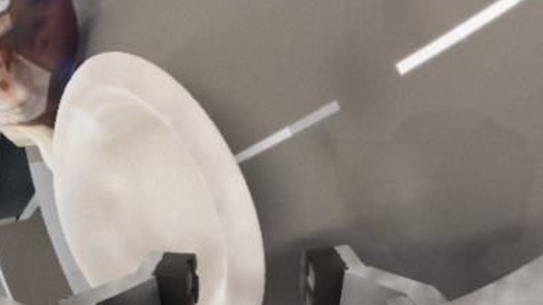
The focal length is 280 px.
How far would my fingertips travel in a straight line to get to the spot at pixel 66,189 in cm? Reply in plain English.
I'd put it at 13.0 cm.
Looking at the wrist camera feed, what's the up/down separation between the spot at pixel 60,55 and the gripper's pointing line in cm? Reply in plain English.
Target offset 9.5 cm up.
I need to line up with the spot at pixel 60,55. How far sideways in cm? Reply in plain English.
Just about 14.1 cm left.
